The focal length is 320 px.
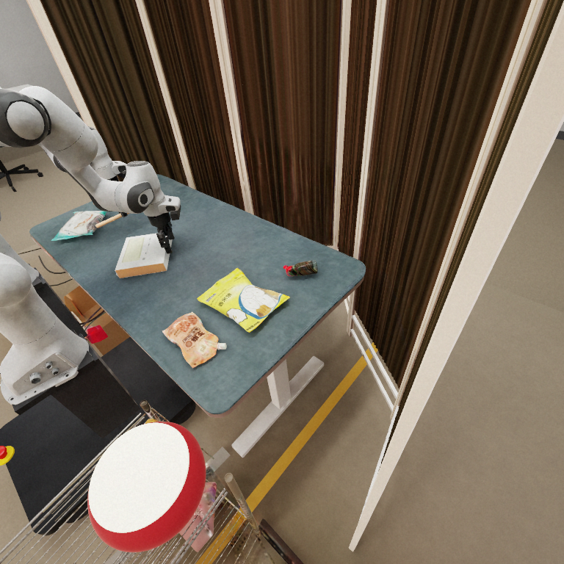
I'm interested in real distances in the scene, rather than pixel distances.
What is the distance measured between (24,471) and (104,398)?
640 millimetres

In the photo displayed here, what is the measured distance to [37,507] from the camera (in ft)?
3.830

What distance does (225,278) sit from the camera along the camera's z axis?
1.094 m

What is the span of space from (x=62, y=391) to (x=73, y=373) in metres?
0.073

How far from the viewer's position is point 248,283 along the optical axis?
105.4cm

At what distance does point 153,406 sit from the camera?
1417 mm

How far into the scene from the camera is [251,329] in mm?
930

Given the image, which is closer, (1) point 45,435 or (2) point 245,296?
(2) point 245,296

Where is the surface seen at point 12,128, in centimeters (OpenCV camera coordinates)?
(-50.8, -29.0, 60.4)

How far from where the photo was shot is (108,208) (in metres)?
1.029

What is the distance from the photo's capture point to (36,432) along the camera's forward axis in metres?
1.374

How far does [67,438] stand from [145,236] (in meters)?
0.910

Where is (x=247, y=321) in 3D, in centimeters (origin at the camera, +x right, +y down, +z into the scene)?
(-10.1, 11.6, 94.5)

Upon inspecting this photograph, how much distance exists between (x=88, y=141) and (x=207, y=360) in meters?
0.636

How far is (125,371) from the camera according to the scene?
1.562 metres

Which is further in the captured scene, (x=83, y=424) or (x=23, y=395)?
(x=83, y=424)

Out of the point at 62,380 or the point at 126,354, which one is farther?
the point at 126,354
